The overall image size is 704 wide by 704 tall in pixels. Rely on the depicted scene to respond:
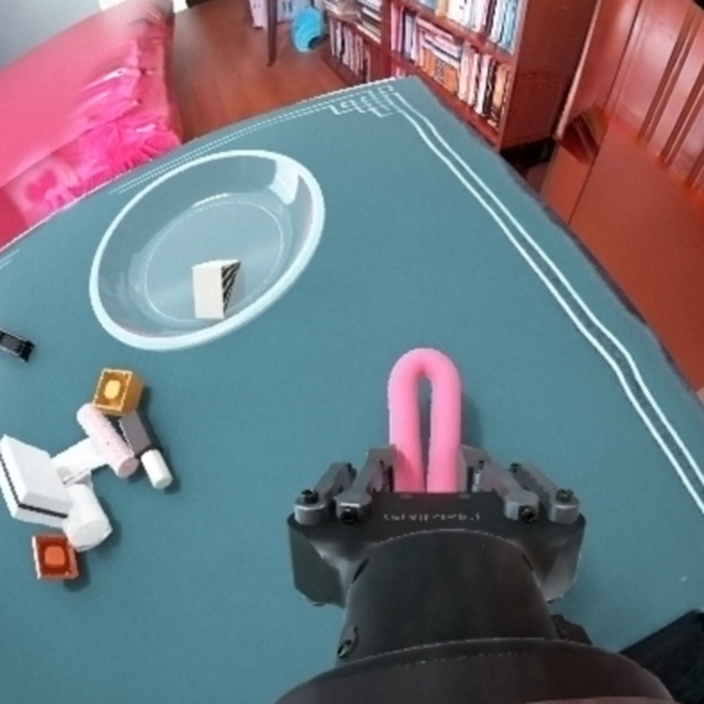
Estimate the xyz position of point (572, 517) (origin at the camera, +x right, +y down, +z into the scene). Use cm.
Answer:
(6.4, 5.0, 10.6)

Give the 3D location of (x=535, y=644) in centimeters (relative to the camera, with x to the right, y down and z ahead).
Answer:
(2.1, 3.6, 3.9)

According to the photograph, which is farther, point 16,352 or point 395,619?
point 16,352

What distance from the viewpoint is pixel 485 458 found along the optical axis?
178 millimetres

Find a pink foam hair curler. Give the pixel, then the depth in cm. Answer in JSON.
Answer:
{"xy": [401, 383], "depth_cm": 23.7}

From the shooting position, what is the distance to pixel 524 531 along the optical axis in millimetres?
106

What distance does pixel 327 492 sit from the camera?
0.424 ft

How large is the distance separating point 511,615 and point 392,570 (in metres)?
0.03

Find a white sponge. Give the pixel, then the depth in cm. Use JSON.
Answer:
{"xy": [33, 476], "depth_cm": 22.5}

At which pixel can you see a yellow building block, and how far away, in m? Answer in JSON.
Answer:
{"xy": [120, 390], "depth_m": 0.298}

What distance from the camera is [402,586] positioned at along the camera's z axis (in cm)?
7.1

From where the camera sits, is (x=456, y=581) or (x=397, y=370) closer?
(x=456, y=581)

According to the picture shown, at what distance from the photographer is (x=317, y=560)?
108 mm

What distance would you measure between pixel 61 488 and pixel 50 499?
2.3 centimetres

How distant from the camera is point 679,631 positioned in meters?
0.18

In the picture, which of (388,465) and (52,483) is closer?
(388,465)

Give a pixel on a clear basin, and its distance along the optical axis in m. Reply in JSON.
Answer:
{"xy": [231, 215], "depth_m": 0.398}

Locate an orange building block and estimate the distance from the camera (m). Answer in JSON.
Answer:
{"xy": [49, 561], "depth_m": 0.233}

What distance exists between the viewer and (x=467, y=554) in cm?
7.8

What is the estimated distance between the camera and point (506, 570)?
74 millimetres

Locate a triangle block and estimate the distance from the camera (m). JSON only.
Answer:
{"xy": [209, 277], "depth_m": 0.328}

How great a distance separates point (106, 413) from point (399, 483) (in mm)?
248

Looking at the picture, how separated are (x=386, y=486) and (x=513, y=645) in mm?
128
